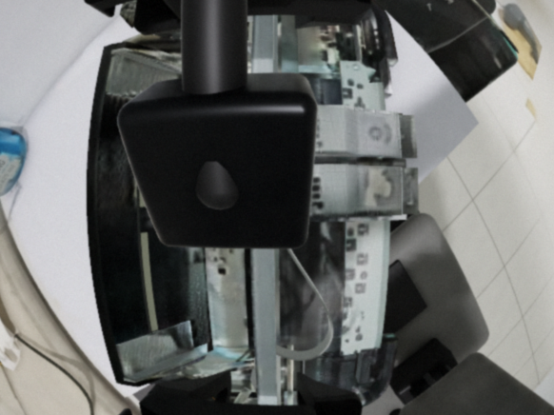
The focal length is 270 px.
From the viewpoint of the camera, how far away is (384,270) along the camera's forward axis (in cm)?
21.8

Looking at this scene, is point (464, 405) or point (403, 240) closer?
point (464, 405)

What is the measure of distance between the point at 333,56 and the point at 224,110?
229 mm

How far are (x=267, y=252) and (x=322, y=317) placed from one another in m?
0.113

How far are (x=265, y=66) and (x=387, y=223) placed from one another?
15.7 centimetres

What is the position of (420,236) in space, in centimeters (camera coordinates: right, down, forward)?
(31.3, 6.5, 53.4)

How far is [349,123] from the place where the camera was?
0.163 m

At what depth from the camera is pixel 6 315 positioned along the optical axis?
8.91 inches

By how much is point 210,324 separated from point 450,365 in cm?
56.6

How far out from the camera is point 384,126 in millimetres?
168

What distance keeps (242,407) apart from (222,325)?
0.459 ft

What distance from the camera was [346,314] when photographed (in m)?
0.220

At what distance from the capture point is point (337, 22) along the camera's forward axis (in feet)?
0.275

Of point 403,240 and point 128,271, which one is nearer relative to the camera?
point 128,271

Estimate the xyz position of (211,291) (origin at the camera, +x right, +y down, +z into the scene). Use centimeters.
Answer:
(-5.5, 7.2, 21.8)

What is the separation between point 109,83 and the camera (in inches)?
5.49

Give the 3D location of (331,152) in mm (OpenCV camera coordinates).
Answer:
(34, -34, 164)

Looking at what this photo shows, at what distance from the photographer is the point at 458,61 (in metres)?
0.313

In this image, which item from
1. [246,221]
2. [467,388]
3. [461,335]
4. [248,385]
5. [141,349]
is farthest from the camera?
[461,335]

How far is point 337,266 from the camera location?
0.734 feet

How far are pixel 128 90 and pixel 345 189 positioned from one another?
0.159 meters

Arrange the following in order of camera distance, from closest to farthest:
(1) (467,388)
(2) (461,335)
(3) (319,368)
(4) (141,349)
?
(4) (141,349)
(3) (319,368)
(1) (467,388)
(2) (461,335)
